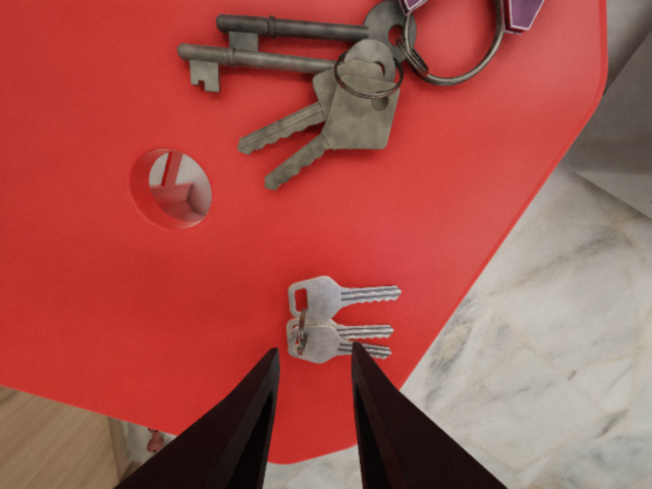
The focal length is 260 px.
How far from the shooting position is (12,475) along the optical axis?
41.3 cm

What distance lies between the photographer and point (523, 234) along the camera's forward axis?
1.896 feet

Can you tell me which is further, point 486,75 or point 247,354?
point 247,354

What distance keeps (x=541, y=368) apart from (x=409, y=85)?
91.1 cm

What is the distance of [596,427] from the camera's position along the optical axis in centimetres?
77.3

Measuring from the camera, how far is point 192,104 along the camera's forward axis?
9.4cm

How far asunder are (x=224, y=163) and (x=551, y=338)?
0.889m

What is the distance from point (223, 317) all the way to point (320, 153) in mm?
87

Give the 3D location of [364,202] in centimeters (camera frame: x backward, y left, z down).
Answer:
(-10.6, -1.6, -1.7)

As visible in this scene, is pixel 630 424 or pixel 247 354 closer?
pixel 247 354

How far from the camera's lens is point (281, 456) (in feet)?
0.504

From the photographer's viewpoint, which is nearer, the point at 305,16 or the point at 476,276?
the point at 305,16

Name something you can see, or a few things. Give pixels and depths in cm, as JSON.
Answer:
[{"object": "silver keys", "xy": [314, 333], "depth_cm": 11.9}]

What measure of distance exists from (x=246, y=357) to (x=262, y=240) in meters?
0.063

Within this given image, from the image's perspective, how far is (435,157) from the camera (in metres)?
0.101

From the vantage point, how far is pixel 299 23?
0.083 meters

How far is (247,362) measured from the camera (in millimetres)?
131

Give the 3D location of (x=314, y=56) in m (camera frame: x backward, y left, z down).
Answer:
(-0.090, 0.004, -0.065)
